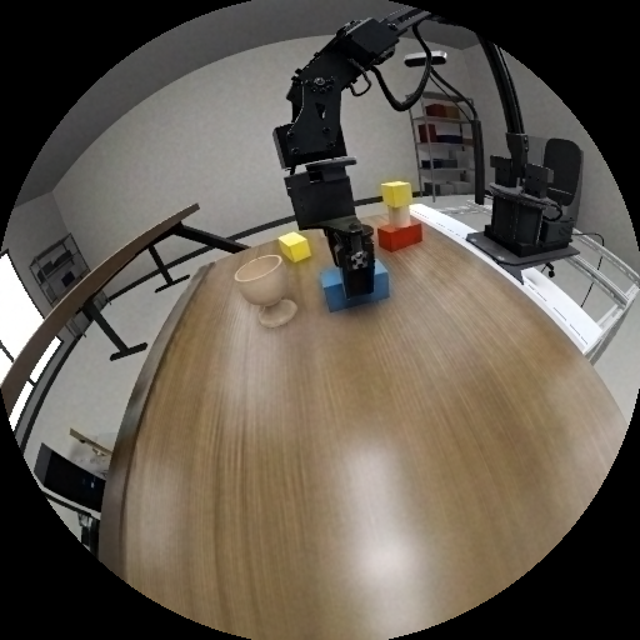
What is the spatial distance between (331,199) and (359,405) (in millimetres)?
146

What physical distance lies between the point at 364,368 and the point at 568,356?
184mm

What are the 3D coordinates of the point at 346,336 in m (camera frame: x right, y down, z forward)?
(0.023, 0.014, 0.188)

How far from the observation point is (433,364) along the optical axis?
0.146m

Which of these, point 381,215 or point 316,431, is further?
point 381,215

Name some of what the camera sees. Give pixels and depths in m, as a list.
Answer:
- natural wood cylinder (399,216): 0.260 m
- red block (398,240): 0.276 m
- long yellow block (300,251): 0.316 m
- cup (265,284): 0.185 m
- yellow cube (391,195): 0.241 m

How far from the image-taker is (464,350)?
146 millimetres

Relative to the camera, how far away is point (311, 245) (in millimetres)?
360

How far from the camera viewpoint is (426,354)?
154mm

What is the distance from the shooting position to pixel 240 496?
4.05 inches

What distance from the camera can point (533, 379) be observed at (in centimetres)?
10.7

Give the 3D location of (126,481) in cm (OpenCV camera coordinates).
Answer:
(-17.0, 14.2, 10.8)

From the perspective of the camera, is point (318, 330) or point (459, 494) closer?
point (459, 494)

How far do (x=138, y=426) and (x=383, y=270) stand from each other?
28.4cm

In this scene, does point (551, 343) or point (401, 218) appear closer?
point (551, 343)

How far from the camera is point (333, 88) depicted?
0.089 m

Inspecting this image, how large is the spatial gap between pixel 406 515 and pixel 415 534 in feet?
0.042

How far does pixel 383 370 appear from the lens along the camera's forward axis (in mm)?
154
